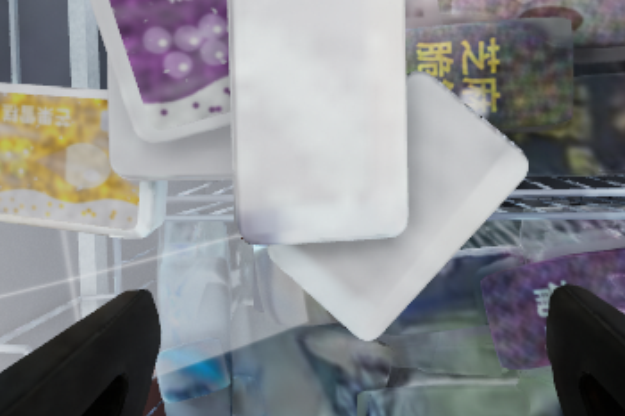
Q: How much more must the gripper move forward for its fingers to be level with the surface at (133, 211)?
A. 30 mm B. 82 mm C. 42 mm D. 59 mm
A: B
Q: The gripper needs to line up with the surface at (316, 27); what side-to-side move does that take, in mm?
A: left by 10 mm
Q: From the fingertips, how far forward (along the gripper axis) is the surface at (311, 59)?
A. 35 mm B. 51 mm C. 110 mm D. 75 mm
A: D
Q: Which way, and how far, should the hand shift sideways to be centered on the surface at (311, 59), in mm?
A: left by 12 mm
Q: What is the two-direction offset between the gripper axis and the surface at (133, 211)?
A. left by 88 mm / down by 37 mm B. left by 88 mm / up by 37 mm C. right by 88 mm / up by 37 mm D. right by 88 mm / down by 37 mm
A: A
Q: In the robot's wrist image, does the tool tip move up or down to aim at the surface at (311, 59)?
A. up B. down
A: A
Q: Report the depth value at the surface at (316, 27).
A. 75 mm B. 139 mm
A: B
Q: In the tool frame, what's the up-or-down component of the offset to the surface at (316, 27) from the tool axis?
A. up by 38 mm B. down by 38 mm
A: A
